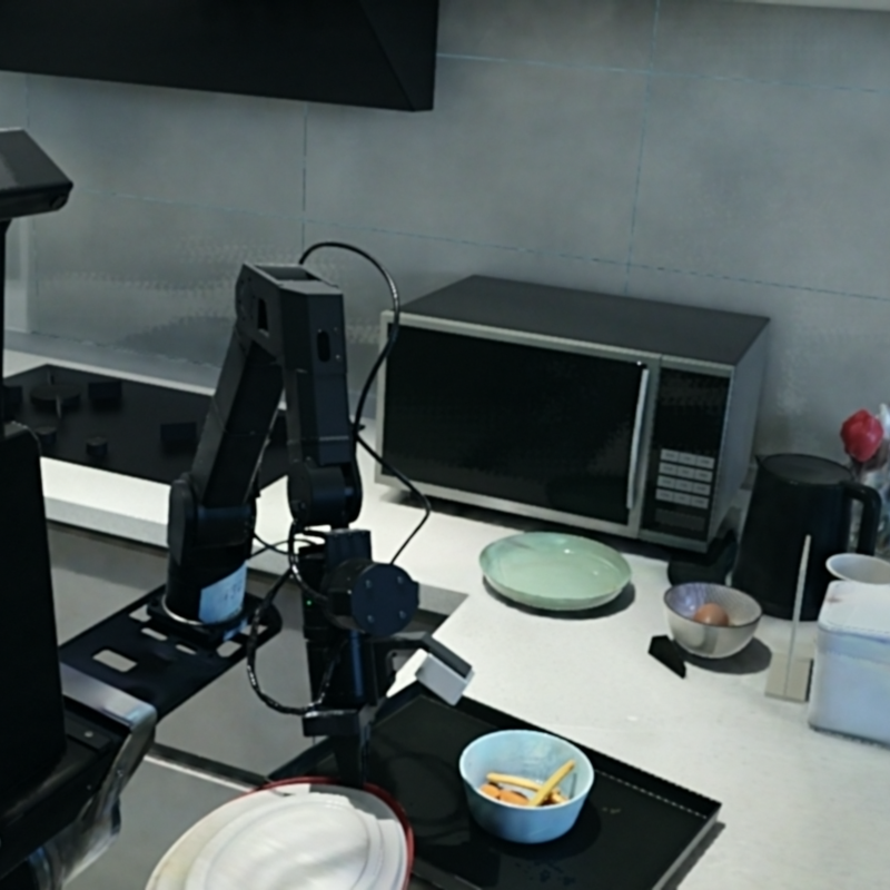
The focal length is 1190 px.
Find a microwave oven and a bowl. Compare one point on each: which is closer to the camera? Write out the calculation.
Microwave oven: pixel (666, 453), depth ≈ 160.5 cm
Bowl: pixel (690, 599), depth ≈ 145.8 cm
Depths: 145.8 < 160.5
Closer: bowl
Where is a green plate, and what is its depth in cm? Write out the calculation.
Pixel: (522, 577)
Opposite edges: (482, 571), (631, 571)
Apparent size = 631 - 482 = 149 px
True size ≈ 19.6 cm
Distance from the camera = focal length · true size / apparent size = 1190 · 19.6 / 149 = 156.5 cm
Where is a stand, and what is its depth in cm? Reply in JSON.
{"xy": [782, 673], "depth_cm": 137.3}
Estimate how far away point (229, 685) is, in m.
1.744
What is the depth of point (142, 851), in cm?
191.1
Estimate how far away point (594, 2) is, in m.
1.837
